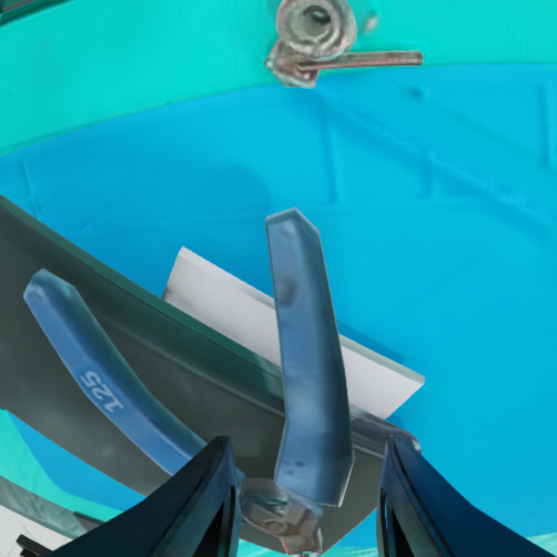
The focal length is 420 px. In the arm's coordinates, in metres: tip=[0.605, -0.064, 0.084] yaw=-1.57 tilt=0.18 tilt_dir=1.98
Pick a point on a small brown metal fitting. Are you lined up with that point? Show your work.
Small brown metal fitting: at (312, 29)
Where the gripper would land: (311, 436)
Error right in the image ≈ -0.003 m
Error up in the image ≈ 0.093 m
Image right, in the arm's axes = (cos(yaw), sin(yaw)) = (cos(-1.57), sin(-1.57)) = (0.001, -1.000)
Image up, in the arm's axes = (-sin(yaw), cos(yaw)) = (1.000, 0.001)
Move = error right × image right + error up × image up = -0.003 × (0.001, -1.000) + 0.093 × (1.000, 0.001) = (0.093, 0.003) m
Target = tip + move = (0.605, -0.064) + (0.093, 0.003) = (0.698, -0.061) m
Length of the move = √(0.093² + 0.003²) = 0.093 m
Lined up (within 0.02 m)? 0.093 ≥ 0.02, so no
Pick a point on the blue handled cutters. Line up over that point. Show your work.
Blue handled cutters: at (305, 313)
Where the gripper would land: (311, 436)
Error right in the image ≈ -0.002 m
Error up in the image ≈ 0.036 m
Image right, in the arm's axes = (cos(yaw), sin(yaw)) = (cos(-1.57), sin(-1.57)) = (0.001, -1.000)
Image up, in the arm's axes = (-sin(yaw), cos(yaw)) = (1.000, 0.001)
Move = error right × image right + error up × image up = -0.002 × (0.001, -1.000) + 0.036 × (1.000, 0.001) = (0.036, 0.002) m
Target = tip + move = (0.605, -0.064) + (0.036, 0.002) = (0.641, -0.062) m
Length of the move = √(0.036² + 0.002²) = 0.036 m
Lined up already (within 0.02 m)? 0.036 ≥ 0.02, so no
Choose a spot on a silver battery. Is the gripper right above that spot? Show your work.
Silver battery: at (243, 307)
Where the gripper would land: (311, 436)
Error right in the image ≈ -0.019 m
Error up in the image ≈ 0.029 m
Image right, in the arm's axes = (cos(yaw), sin(yaw)) = (cos(-1.57), sin(-1.57)) = (0.001, -1.000)
Image up, in the arm's axes = (-sin(yaw), cos(yaw)) = (1.000, 0.001)
Move = error right × image right + error up × image up = -0.019 × (0.001, -1.000) + 0.029 × (1.000, 0.001) = (0.029, 0.019) m
Target = tip + move = (0.605, -0.064) + (0.029, 0.019) = (0.634, -0.045) m
Length of the move = √(0.029² + 0.019²) = 0.035 m
Lined up (within 0.02 m)? 0.035 ≥ 0.02, so no
